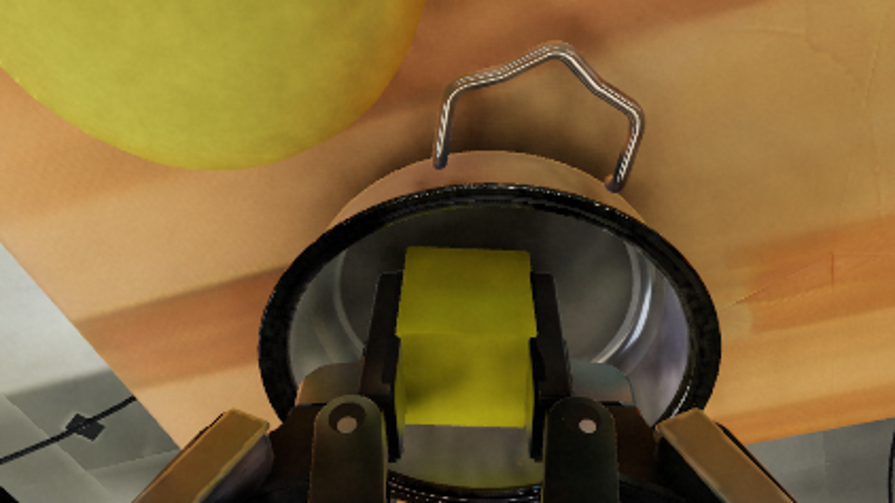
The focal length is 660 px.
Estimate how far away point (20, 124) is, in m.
0.146
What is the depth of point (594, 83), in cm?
11.4
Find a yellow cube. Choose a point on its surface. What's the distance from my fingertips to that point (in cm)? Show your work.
Where the fingertips would meet: pixel (465, 305), depth ≈ 16.1 cm
Yellow cube: pixel (469, 293), depth ≈ 14.4 cm
Forward = object depth - fingertip depth = 14.4 - 16.1 = -1.7 cm
Right of the fingertips ≈ 0.1 cm
Down from the fingertips ≈ -0.5 cm
Straight-line distance = sqrt(forward^2 + right^2 + down^2) = sqrt((-1.7)^2 + 0.1^2 + (-0.5)^2) = 1.8 cm
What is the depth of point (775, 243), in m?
0.163
